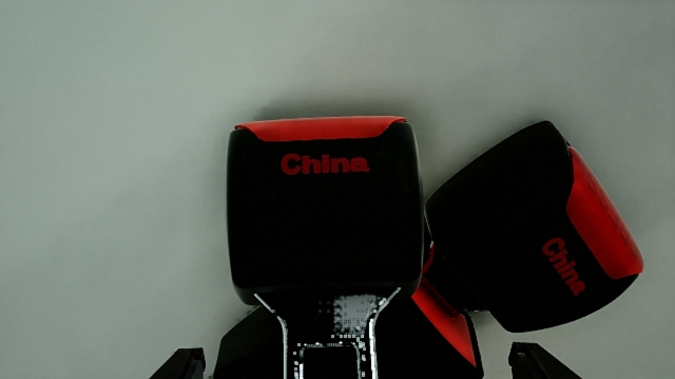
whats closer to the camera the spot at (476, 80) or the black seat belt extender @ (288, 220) the black seat belt extender @ (288, 220)
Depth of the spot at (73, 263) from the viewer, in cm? around 20 cm
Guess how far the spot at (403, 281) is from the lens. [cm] around 15 cm
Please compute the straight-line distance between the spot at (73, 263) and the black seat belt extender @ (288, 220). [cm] around 9 cm
